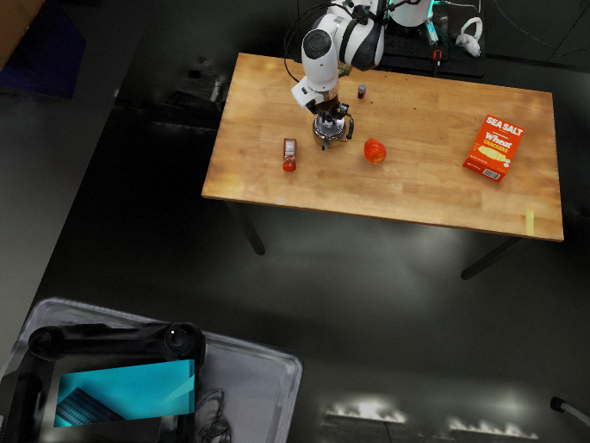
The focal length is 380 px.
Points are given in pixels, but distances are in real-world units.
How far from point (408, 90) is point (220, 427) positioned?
4.453ft

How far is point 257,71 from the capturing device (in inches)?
57.03

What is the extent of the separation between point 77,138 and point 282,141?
1.567m

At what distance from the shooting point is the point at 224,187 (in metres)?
1.282

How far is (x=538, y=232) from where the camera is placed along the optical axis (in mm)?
1136

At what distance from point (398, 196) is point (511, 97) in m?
0.608

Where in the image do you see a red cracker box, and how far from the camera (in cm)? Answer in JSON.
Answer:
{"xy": [491, 154], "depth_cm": 118.5}

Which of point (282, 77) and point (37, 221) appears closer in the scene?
point (282, 77)

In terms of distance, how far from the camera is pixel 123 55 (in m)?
2.559

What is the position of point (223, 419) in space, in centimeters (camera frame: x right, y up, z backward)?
(-23.1, -66.4, -128.6)

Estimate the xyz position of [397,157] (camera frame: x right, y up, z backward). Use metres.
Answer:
(0.360, 0.223, -1.276)

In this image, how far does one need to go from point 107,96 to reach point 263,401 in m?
2.030

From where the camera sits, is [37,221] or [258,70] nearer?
[258,70]

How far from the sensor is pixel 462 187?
121.6 centimetres

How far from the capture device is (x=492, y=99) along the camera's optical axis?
1335 millimetres

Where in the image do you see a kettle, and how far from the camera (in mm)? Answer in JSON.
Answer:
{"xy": [325, 141], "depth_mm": 1257}

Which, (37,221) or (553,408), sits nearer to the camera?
(553,408)

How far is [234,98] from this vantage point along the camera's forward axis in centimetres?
141.0

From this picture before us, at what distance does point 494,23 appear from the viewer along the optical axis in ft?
7.029
